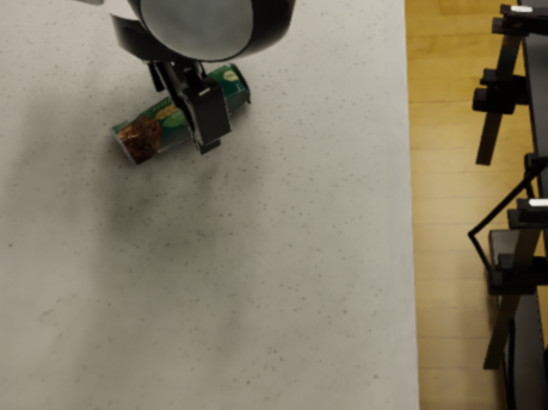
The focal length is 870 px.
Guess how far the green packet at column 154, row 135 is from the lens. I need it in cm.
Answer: 76.9 cm.
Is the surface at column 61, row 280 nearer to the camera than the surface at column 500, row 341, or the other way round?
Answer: The surface at column 61, row 280.
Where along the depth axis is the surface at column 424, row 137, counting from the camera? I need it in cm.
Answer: 178.2 cm.
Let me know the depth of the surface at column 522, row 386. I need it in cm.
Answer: 142.5 cm.
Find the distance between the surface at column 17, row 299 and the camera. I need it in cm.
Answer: 72.7 cm.
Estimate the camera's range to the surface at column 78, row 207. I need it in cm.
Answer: 76.5 cm.
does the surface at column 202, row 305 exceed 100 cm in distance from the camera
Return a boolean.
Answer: False
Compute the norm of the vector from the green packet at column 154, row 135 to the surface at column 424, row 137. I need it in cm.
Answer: 109.7 cm.
